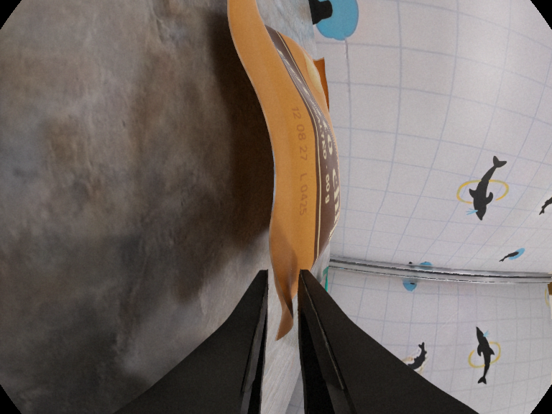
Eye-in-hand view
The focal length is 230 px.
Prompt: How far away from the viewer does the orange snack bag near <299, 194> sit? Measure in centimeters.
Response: 7.6 centimeters.

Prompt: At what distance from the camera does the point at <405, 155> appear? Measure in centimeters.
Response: 33.7 centimeters.

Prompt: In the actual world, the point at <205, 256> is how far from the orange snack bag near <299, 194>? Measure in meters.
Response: 0.045 meters.

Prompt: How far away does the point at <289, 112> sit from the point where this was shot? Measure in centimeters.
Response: 6.7 centimeters.

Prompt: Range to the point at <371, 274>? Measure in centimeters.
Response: 62.5 centimeters.

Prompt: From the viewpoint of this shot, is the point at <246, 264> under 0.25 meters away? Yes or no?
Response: Yes.

